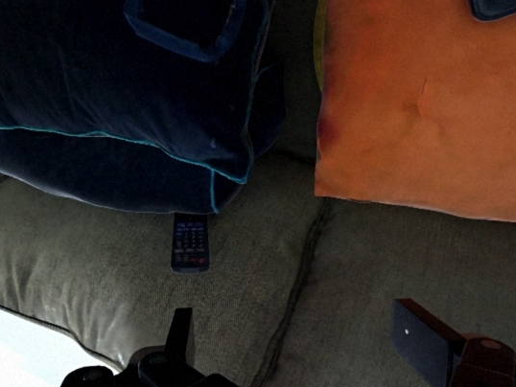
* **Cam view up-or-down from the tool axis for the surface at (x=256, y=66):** up
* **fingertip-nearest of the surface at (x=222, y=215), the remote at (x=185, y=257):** remote at (x=185, y=257)
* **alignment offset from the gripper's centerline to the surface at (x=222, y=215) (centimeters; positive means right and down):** [-2.4, 2.5]
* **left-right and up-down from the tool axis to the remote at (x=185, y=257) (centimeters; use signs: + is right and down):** [-7.3, 5.9]
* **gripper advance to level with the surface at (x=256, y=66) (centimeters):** 27.3
